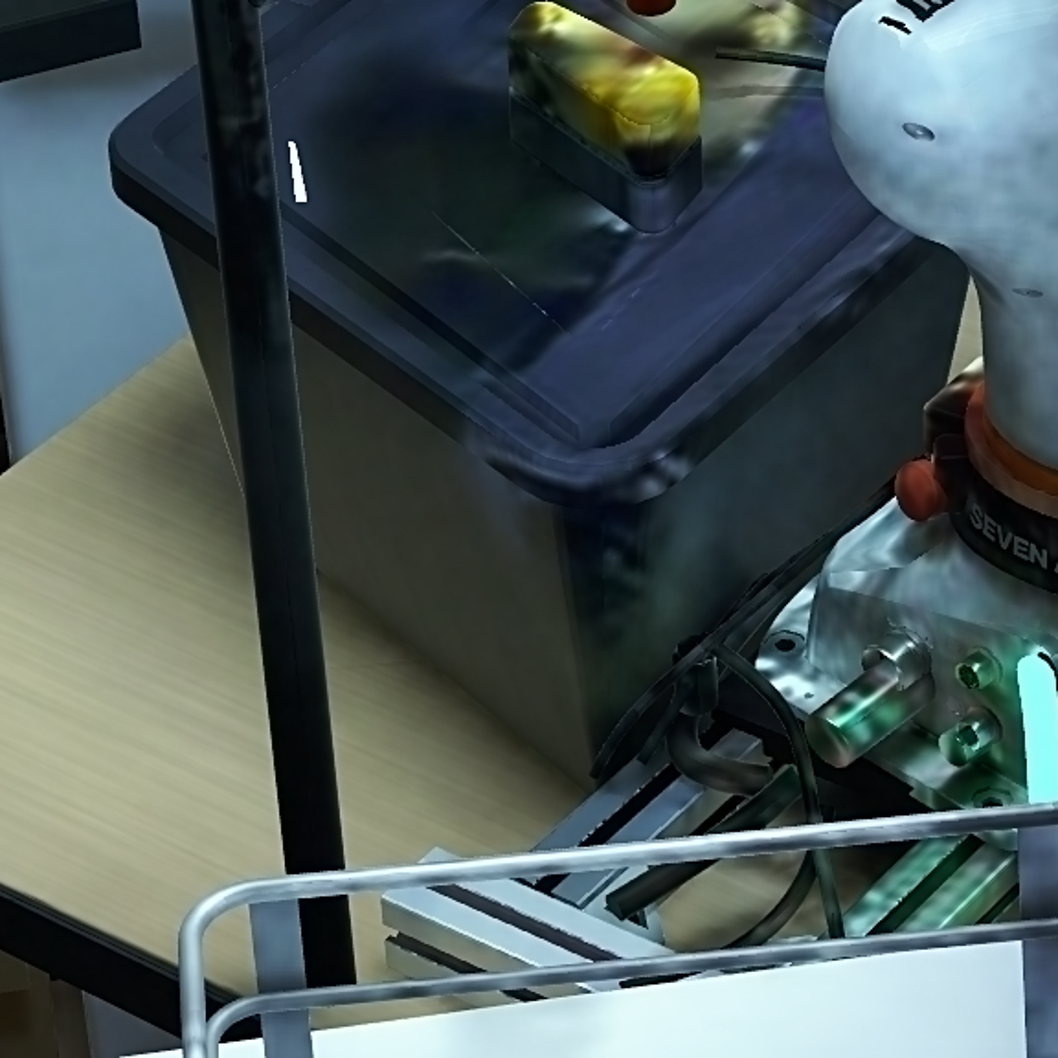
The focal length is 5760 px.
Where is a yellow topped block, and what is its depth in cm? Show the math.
Pixel: (638, 171)
Opposite edges: (507, 40), (703, 179)
Span in pixels = √((703 − 507)² + (179 − 40)²) = 240 px
True span ≈ 10.2 cm
Distance = focal length × true span ÷ span in pixels = 5760 × 10.2 ÷ 240 = 244.8 cm
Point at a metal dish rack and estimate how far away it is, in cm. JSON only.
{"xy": [278, 1016], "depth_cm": 189.0}
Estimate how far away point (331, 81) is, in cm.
250.6
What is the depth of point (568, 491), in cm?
226.2
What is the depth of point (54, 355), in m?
2.964
